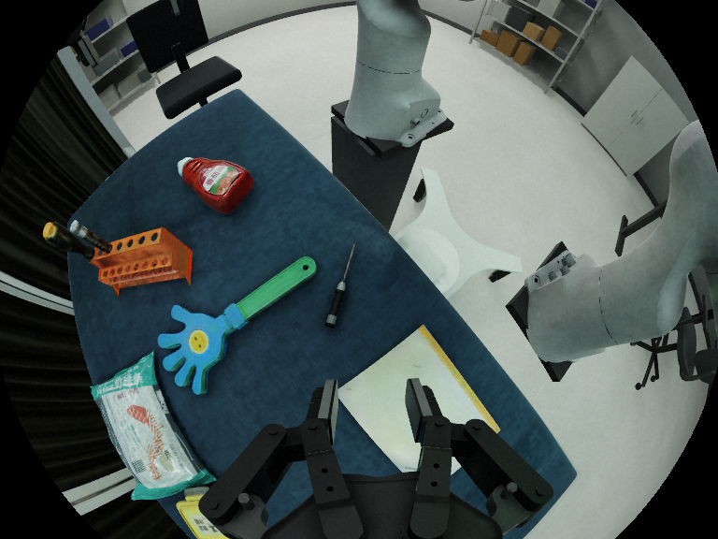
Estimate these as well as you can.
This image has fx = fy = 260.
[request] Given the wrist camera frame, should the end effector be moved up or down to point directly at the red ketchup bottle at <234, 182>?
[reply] Up.
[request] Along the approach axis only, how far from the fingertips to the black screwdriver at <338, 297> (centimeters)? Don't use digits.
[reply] Nineteen centimetres.
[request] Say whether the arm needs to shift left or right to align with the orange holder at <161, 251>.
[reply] Left.
